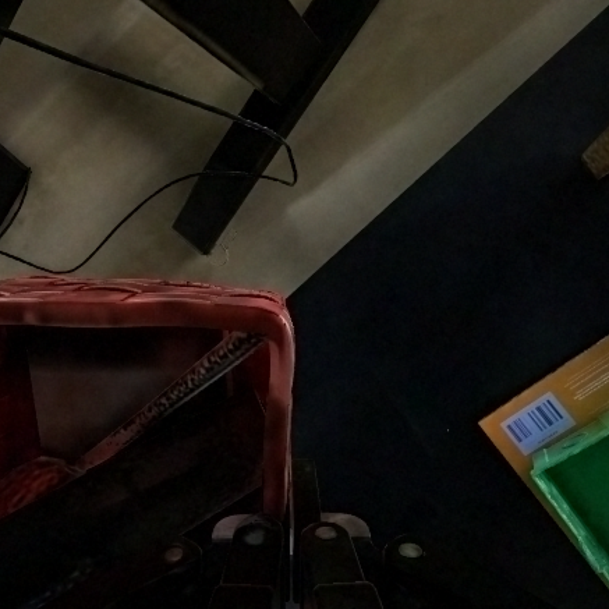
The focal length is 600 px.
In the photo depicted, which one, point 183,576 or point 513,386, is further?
point 513,386

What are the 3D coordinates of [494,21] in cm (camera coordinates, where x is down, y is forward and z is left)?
(-40.8, 87.1, -27.3)

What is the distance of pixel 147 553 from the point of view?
128 millimetres

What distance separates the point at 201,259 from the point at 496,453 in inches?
25.55

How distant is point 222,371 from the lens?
0.595 feet

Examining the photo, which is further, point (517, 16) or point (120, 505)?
point (517, 16)

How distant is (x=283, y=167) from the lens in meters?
0.975

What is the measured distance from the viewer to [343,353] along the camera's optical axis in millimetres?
548

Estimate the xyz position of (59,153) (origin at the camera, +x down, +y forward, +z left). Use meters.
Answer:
(-0.280, 1.098, 0.456)

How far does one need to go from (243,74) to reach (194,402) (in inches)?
23.84

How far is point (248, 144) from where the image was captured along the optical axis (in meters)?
0.897

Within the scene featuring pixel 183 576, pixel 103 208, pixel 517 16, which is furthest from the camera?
pixel 103 208

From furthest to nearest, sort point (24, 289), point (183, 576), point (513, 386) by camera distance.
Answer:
point (513, 386) → point (24, 289) → point (183, 576)

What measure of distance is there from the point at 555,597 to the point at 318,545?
0.471 m

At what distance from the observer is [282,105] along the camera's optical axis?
2.883ft

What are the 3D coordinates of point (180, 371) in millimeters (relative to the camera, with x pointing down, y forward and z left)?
(25, 220, 46)

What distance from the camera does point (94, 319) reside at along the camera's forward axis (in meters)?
0.138

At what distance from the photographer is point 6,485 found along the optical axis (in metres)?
0.238

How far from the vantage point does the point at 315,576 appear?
12.1 centimetres

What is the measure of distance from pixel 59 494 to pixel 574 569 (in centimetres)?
46.3

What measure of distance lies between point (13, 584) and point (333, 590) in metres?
0.116

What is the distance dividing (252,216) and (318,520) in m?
0.877

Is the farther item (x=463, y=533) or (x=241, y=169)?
(x=241, y=169)
